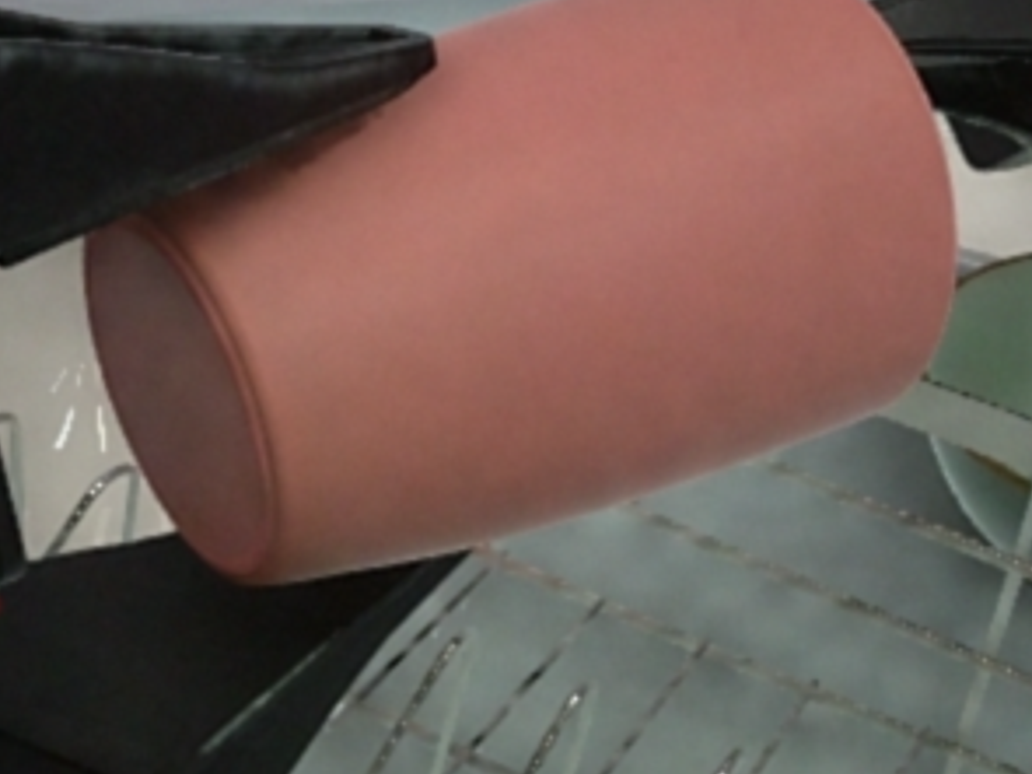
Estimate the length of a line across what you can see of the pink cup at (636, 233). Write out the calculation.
Real size ≈ 12.0 cm
Edges: (112, 408), (940, 132)
Size in pixels = √((940 - 112)² + (408 - 132)²) = 873 px
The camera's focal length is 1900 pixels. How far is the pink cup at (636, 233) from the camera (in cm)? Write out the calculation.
Depth = focal length · real size / size in pixels = 1900 · 12.0 / 873 = 26.1 cm
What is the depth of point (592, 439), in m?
0.251
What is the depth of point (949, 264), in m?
0.277
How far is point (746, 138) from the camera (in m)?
0.255
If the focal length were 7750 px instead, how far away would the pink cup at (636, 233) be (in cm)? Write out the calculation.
Depth = focal length · real size / size in pixels = 7750 · 12.0 / 873 = 106.5 cm
